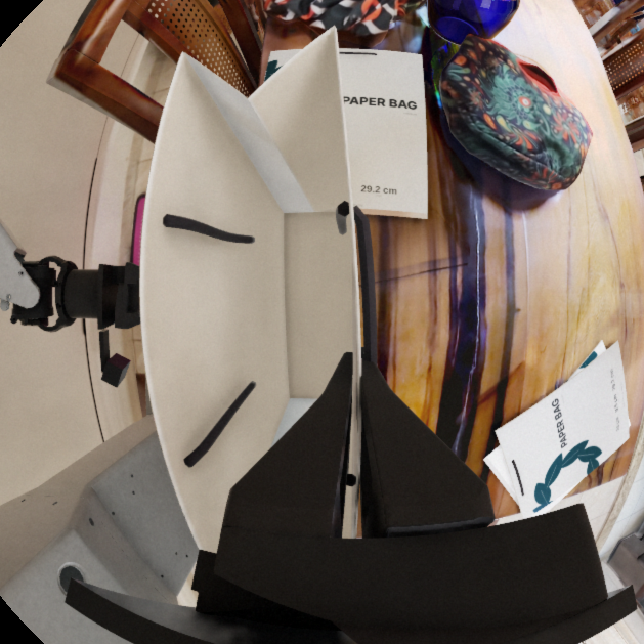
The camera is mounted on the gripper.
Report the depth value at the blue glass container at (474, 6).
219 mm.
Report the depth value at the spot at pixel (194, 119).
107 mm.
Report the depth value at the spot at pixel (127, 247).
1230 mm.
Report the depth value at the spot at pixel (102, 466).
274 mm.
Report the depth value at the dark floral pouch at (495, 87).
293 mm.
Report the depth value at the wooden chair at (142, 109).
231 mm.
